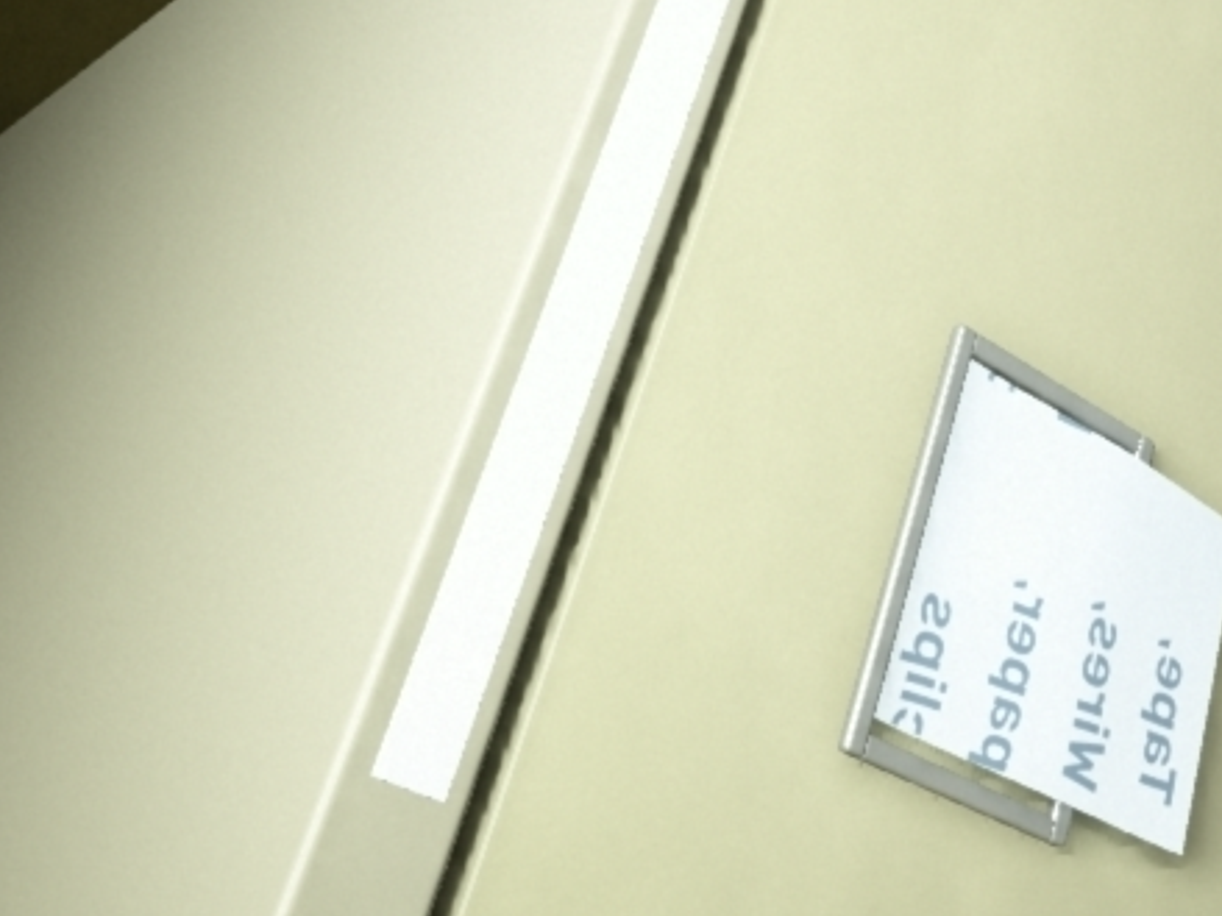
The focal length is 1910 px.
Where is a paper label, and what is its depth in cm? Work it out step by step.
Position in the image: (1022, 549)
Opposite edges: (1027, 787), (1118, 447)
Apparent span = √((1118 − 1027)² + (787 − 447)²) = 352 px
Actual span ≈ 7.0 cm
Distance = focal length × actual span / apparent span = 1910 × 7.0 / 352 = 38.0 cm
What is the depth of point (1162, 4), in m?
0.425
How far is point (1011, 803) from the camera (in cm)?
35.7
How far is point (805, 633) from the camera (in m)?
0.339
